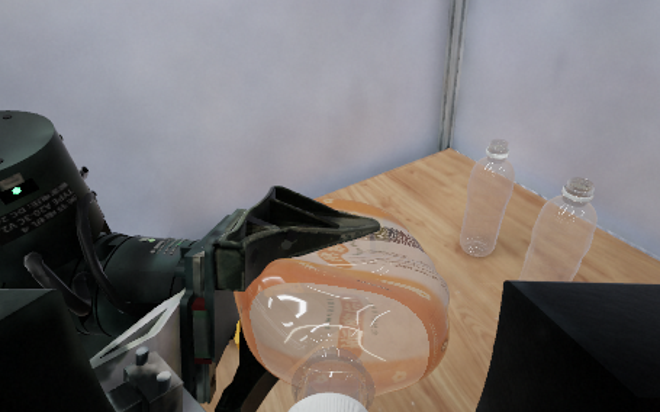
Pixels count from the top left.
Along the camera's viewing axis, the clear bottle at pixel [572, 228] is 368 millimetres out.
In the comparison between point [488, 309] and point [401, 64], the closer to the camera is point [488, 309].
In the real scene, point [488, 309] and the clear bottle at pixel [572, 228] are separated by 177 millimetres, point to point.
The depth of point [657, 135] is 480 millimetres.
